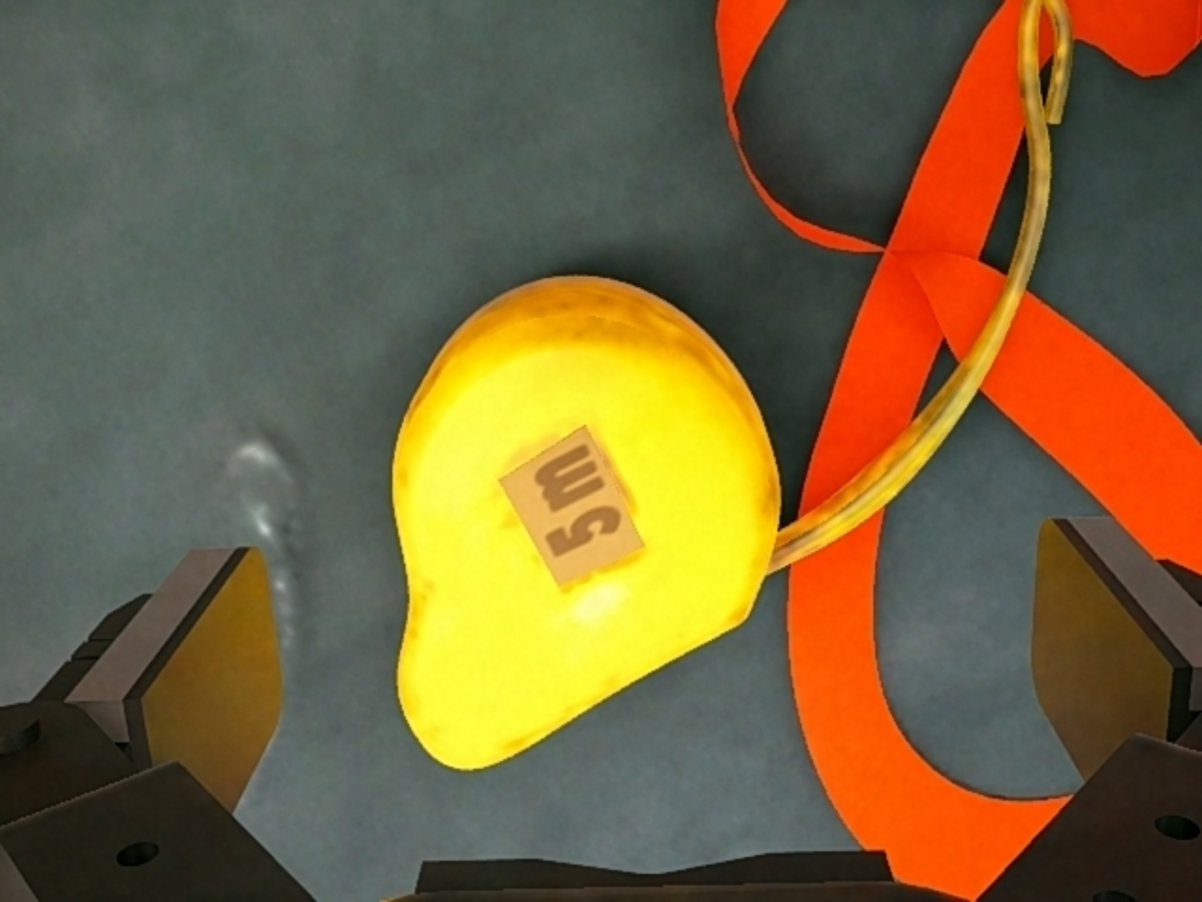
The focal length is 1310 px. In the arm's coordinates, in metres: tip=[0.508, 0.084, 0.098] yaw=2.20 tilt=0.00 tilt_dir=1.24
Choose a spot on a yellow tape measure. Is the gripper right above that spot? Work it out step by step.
Yellow tape measure: at (515, 538)
Going straight down, the gripper lands at: (644, 402)
Offset right in the image ≈ -0.024 m
Offset up in the image ≈ -0.025 m
Image right, in the arm's axes = (cos(yaw), sin(yaw)) = (cos(2.20), sin(2.20)) = (-0.589, 0.808)
Image up, in the arm's axes = (-sin(yaw), cos(yaw)) = (-0.808, -0.589)
Move = offset right × image right + offset up × image up = -0.024 × (-0.589, 0.808) + (-0.025) × (-0.808, -0.589) = (0.034, -0.005) m
New position = tip + move = (0.508, 0.084) + (0.034, -0.005) = (0.542, 0.079) m
Distance to move = √(0.034² + (-0.005)²) = 0.034 m
Lined up (within 0.02 m)? 0.034 ≥ 0.02, so no
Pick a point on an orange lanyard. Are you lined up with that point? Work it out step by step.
Orange lanyard: at (906, 331)
Going straight down, the gripper lands at: (644, 402)
Offset right in the image ≈ 0.051 m
Offset up in the image ≈ 0.002 m
Image right, in the arm's axes = (cos(yaw), sin(yaw)) = (cos(2.20), sin(2.20)) = (-0.589, 0.808)
Image up, in the arm's axes = (-sin(yaw), cos(yaw)) = (-0.808, -0.589)
Move = offset right × image right + offset up × image up = 0.051 × (-0.589, 0.808) + 0.002 × (-0.808, -0.589) = (-0.032, 0.040) m
New position = tip + move = (0.508, 0.084) + (-0.032, 0.040) = (0.476, 0.124) m
Distance to move = √((-0.032)² + 0.040²) = 0.051 m
Lined up (within 0.02 m)? 0.051 ≥ 0.02, so no
